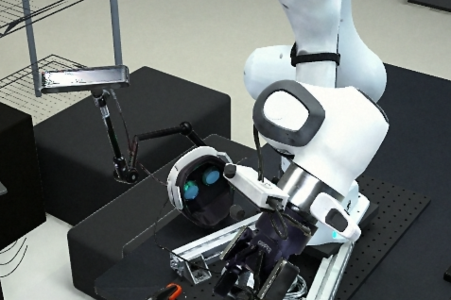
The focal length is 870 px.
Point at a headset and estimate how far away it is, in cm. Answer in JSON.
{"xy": [199, 204], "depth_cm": 184.9}
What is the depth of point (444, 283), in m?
1.691
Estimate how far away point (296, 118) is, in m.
1.161
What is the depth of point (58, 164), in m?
2.924
